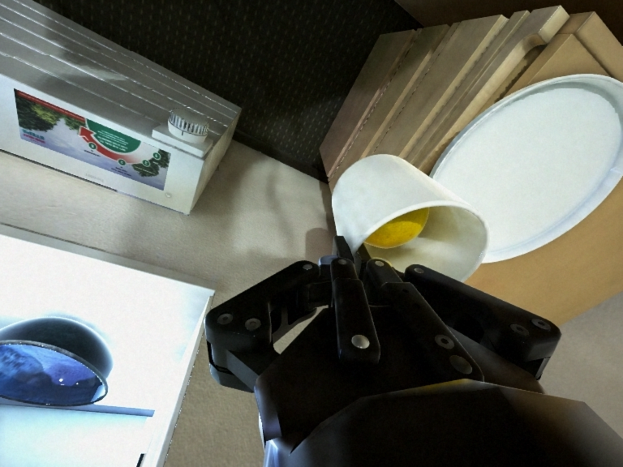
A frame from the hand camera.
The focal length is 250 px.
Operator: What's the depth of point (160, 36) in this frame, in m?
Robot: 0.77m
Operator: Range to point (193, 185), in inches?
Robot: 17in
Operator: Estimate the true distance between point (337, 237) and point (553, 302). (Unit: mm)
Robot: 630mm
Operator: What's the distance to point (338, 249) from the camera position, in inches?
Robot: 6in
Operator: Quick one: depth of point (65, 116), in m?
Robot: 0.36m
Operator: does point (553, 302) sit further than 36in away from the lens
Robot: No
